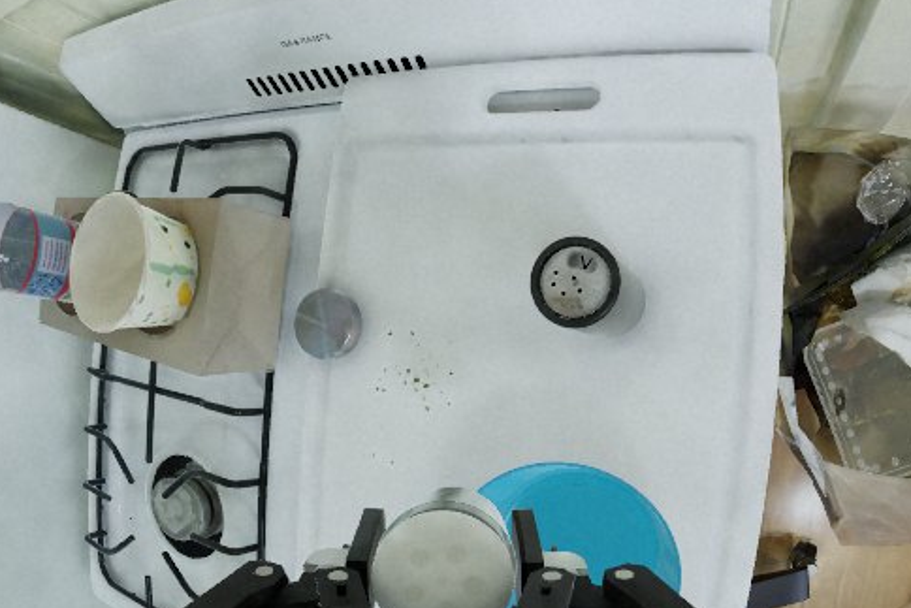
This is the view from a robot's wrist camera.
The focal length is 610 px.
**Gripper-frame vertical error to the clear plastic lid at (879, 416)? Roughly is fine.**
Down by 6 cm.

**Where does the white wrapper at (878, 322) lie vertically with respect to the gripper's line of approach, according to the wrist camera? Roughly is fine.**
Up by 2 cm.

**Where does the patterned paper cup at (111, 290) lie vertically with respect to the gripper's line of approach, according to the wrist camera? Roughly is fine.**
Up by 5 cm.

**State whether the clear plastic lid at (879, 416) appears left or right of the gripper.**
Right.

